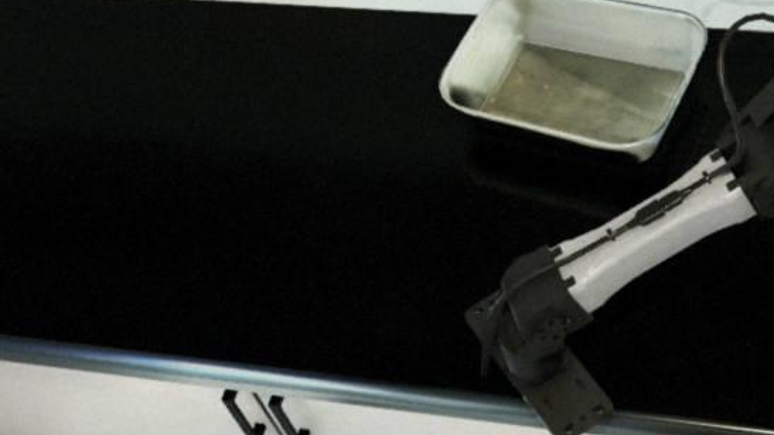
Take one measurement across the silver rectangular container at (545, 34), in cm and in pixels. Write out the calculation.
Real size ≈ 27.9 cm
Edge pixels: (462, 39), (683, 93)
Size in the image = √((683 - 462)² + (93 - 39)²) = 228 px
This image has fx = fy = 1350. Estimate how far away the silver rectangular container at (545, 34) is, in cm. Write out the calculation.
Depth = focal length × real size / size in the image = 1350 × 27.9 / 228 = 165.2 cm
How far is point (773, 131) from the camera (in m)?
1.294
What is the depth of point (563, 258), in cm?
131.8
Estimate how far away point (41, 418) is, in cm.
181.8
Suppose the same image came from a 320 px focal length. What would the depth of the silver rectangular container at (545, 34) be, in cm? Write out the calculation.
Depth = focal length × real size / size in the image = 320 × 27.9 / 228 = 39.2 cm
